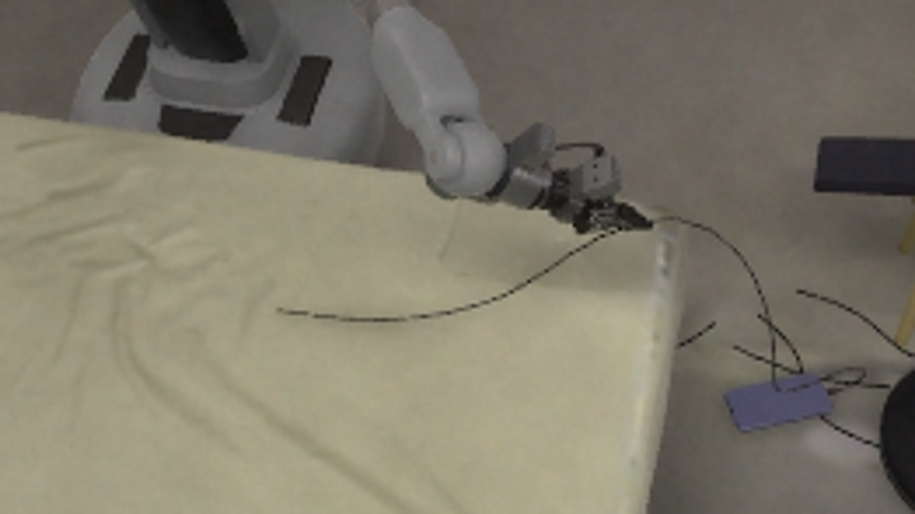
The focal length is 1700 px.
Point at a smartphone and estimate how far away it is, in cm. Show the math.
Location: (811, 400)
Edge pixels: (730, 412), (827, 391)
Span in the image = √((827 − 730)² + (412 − 391)²) = 99 px
Real span ≈ 16.9 cm
Depth = focal length × real span / span in the image = 1700 × 16.9 / 99 = 290.2 cm
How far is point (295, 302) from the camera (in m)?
2.479
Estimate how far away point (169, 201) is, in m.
2.642
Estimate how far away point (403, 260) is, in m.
2.520
